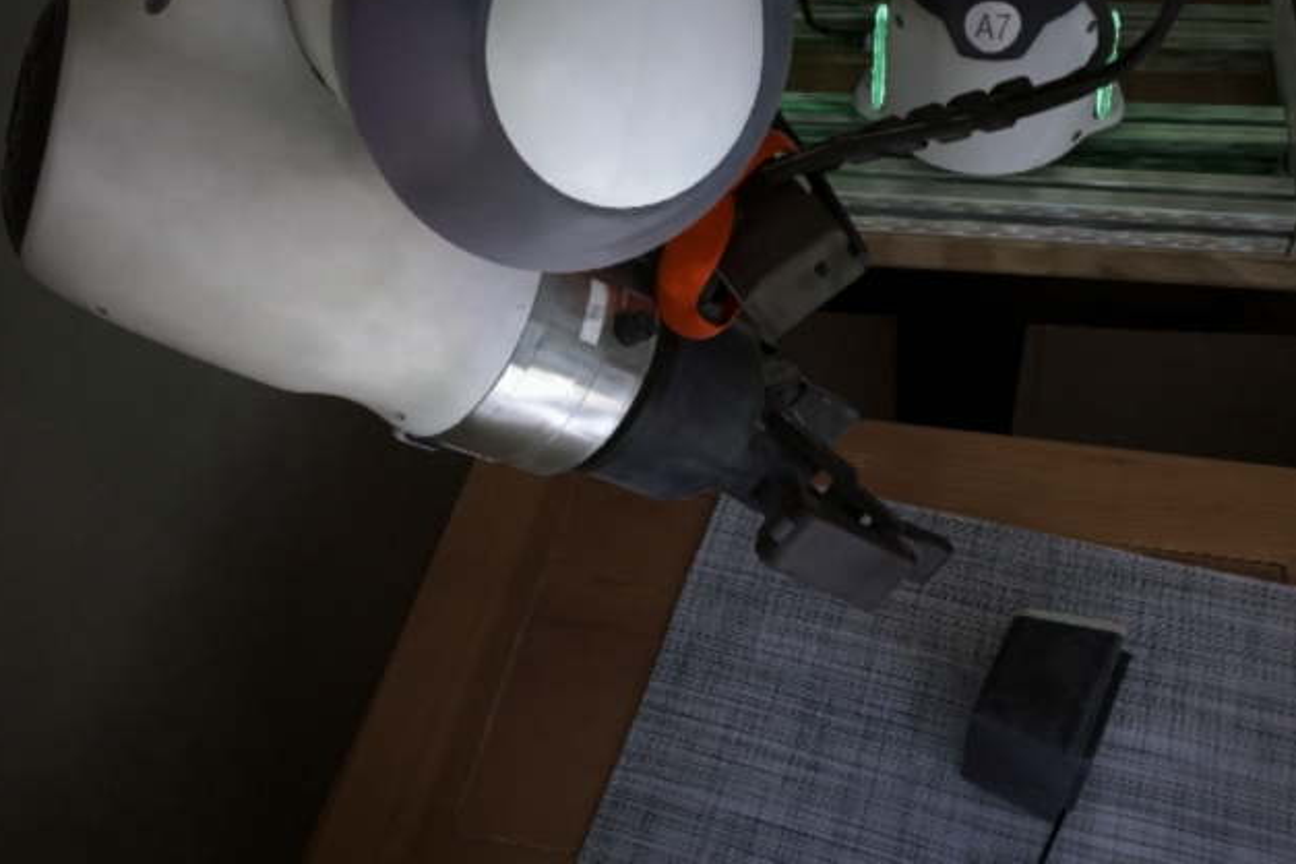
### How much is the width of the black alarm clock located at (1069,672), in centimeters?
approx. 6.6 cm

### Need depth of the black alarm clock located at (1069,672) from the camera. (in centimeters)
approx. 61.8 cm

